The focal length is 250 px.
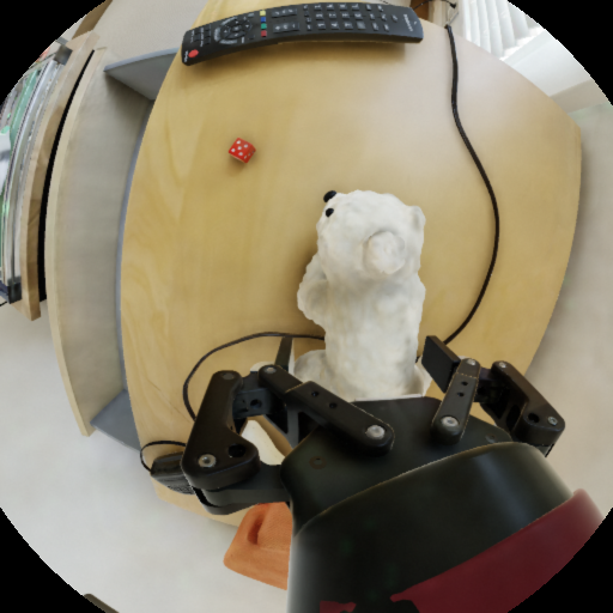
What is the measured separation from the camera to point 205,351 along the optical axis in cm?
22.8

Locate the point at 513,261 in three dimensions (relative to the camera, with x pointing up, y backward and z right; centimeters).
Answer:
(4.4, -18.6, 20.2)

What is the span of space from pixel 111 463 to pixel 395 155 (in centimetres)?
79.9

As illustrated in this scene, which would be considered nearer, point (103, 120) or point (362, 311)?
point (362, 311)

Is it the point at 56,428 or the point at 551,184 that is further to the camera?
the point at 56,428

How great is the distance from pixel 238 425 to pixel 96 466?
659 mm

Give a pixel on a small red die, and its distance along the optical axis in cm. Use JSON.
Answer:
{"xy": [240, 151], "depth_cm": 16.0}

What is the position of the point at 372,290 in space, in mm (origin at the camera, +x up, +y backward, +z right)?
(8, -128, 34)

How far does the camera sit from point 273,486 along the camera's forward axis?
61mm

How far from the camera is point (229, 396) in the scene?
0.295ft

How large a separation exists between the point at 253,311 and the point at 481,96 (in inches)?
12.05

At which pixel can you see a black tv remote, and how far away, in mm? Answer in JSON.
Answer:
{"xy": [205, 48], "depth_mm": 121}

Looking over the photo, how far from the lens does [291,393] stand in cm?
8.8

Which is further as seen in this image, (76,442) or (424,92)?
(76,442)

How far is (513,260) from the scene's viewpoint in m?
0.186

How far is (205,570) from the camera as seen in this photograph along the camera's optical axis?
270mm

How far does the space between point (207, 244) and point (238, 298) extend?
54mm

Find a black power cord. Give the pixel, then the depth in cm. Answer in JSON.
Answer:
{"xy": [493, 202], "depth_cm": 16.9}

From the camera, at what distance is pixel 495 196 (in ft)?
0.543

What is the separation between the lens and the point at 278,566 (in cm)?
15.8
